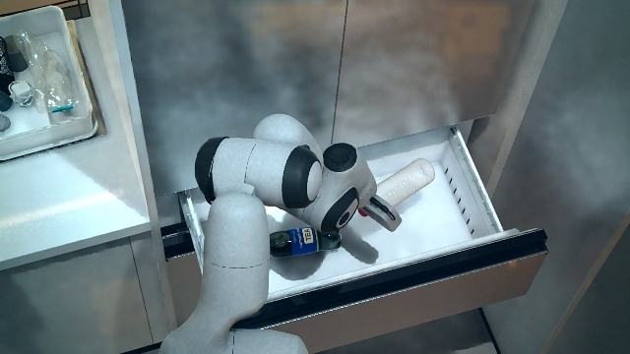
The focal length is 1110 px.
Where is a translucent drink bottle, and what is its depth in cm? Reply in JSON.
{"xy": [418, 169], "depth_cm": 251.5}
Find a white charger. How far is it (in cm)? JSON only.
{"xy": [26, 91], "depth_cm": 244.5}
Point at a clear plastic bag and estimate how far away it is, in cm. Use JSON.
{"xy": [52, 85], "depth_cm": 244.3}
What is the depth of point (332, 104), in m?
2.31
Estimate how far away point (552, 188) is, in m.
2.47
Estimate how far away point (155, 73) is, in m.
2.03
